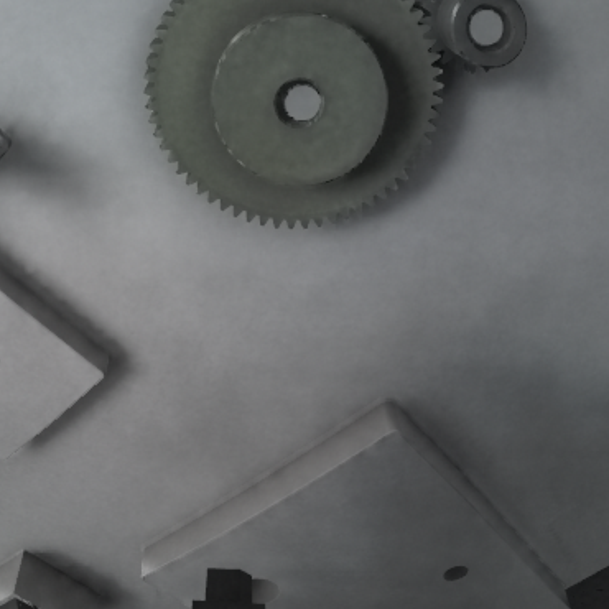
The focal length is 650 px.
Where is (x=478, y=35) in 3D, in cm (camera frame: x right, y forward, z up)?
(3.5, 11.7, 5.2)

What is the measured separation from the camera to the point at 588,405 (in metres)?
0.20

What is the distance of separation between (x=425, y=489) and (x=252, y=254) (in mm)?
90

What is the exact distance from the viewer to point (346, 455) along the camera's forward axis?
0.18 metres

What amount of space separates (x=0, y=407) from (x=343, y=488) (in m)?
0.10

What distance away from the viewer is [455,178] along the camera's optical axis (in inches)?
6.00

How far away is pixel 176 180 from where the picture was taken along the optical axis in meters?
0.15

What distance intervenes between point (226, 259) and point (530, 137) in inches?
3.18

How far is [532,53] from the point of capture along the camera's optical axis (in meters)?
0.14

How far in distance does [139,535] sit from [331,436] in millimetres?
80

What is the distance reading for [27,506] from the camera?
200 millimetres

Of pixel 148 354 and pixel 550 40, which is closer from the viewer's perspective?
pixel 550 40

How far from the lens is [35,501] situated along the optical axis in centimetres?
19.9

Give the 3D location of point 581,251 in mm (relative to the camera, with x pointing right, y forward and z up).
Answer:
(76, 166, 15)

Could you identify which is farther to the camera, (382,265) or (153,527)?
(153,527)

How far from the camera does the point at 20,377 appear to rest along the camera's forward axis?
0.16 m

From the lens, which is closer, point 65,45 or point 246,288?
point 65,45
